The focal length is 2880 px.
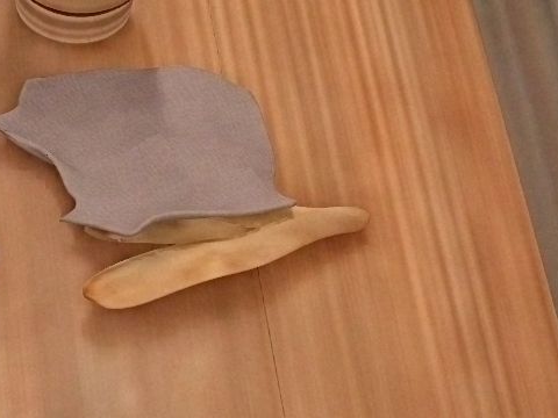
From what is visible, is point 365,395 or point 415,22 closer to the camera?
point 365,395

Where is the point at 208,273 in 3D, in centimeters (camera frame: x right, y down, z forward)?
(-3.6, 3.3, 146.0)

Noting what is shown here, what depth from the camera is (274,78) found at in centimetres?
158.7

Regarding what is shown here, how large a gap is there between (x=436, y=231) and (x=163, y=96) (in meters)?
0.166

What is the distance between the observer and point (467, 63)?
1606 millimetres

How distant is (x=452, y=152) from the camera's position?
5.120 ft

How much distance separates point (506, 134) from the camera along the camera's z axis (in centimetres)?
157.3

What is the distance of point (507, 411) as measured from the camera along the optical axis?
144.6 cm

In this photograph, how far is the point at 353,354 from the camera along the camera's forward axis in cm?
146.2

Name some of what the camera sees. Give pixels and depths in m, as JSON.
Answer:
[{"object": "grey cloth", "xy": [149, 127], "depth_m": 1.531}]

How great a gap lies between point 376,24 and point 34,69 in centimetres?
19.5

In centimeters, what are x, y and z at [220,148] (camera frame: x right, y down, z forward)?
(-3.1, -3.2, 152.3)

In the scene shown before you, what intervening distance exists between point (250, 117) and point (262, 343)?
0.151m

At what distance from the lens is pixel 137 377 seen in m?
1.441

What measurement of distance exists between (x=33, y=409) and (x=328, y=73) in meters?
0.284

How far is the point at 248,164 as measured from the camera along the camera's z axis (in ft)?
4.978

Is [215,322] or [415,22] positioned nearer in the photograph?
[215,322]
